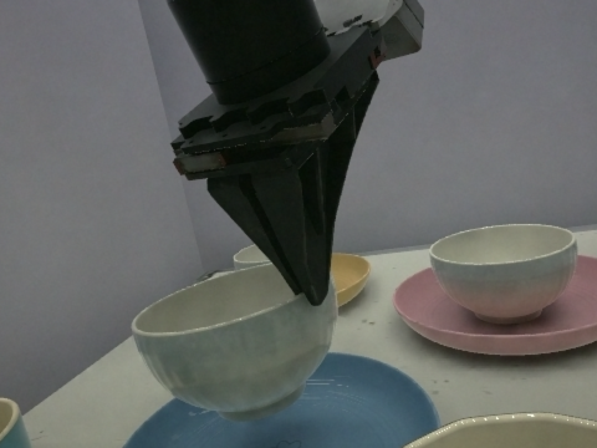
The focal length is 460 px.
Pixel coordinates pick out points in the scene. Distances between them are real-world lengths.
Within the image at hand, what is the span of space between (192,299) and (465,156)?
1.666 feet

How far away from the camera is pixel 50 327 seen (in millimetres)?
520

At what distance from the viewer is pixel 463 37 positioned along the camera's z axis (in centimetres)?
64.4

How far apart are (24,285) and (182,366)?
1.230 ft

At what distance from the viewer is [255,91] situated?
18.7 centimetres

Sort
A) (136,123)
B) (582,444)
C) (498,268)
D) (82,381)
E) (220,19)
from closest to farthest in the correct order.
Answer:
(582,444) → (220,19) → (498,268) → (82,381) → (136,123)

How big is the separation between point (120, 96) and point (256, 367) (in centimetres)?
60.1

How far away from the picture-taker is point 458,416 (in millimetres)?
302

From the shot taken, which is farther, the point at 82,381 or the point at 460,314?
the point at 82,381

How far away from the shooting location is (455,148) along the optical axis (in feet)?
2.228

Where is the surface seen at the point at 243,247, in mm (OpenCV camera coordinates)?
(-99, 41, 816)

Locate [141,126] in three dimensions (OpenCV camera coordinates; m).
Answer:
(-0.254, -0.158, 0.731)

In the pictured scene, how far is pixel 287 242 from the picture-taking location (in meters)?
0.203

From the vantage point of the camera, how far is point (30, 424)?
40.1 cm

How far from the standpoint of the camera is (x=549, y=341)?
0.327 metres

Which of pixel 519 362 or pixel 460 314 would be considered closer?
pixel 519 362

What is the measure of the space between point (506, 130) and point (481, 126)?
33 millimetres
